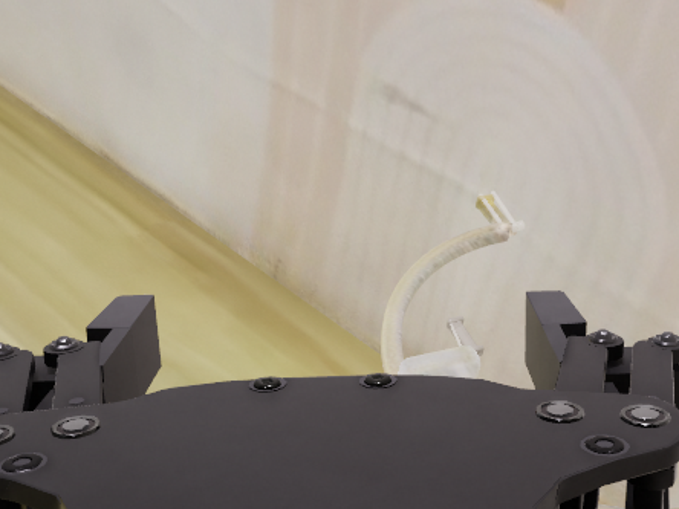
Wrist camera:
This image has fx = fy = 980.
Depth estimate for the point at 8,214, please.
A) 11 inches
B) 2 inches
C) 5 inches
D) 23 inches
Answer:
D)
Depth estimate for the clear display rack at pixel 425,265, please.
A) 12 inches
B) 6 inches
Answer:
A)
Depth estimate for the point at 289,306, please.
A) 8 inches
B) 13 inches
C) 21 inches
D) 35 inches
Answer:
C)
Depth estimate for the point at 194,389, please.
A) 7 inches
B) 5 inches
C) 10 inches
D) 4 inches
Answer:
B)
